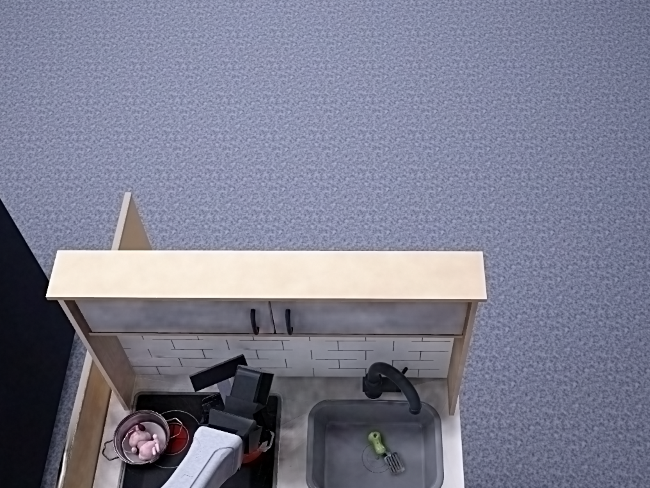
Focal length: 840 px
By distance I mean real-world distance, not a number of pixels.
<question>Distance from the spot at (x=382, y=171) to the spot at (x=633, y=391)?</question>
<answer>About 0.97 metres</answer>
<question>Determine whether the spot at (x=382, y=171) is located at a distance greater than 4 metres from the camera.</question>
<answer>No</answer>
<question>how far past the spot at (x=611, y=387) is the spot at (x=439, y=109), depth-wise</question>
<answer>About 0.56 metres</answer>
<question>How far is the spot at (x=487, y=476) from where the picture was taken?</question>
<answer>About 2.08 metres</answer>
